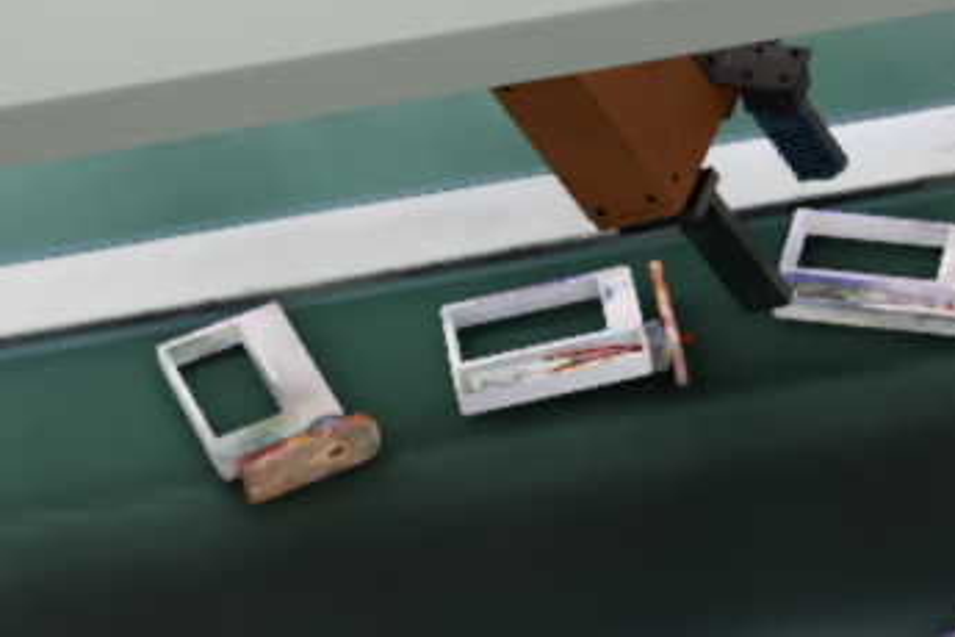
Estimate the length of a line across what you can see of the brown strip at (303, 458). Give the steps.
Physical size ≈ 6.3 cm
Edge pixels: (243, 482), (379, 429)
Size in the image = √((379 − 243)² + (482 − 429)²) = 146 px
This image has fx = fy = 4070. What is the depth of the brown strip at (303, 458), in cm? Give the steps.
Depth = focal length × physical size ÷ size in the image = 4070 × 6.3 ÷ 146 = 175.6 cm
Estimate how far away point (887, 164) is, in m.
1.871
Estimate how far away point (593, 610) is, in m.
1.692
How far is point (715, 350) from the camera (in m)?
1.800
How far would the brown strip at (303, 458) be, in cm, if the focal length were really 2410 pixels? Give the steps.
Depth = focal length × physical size ÷ size in the image = 2410 × 6.3 ÷ 146 = 104.0 cm
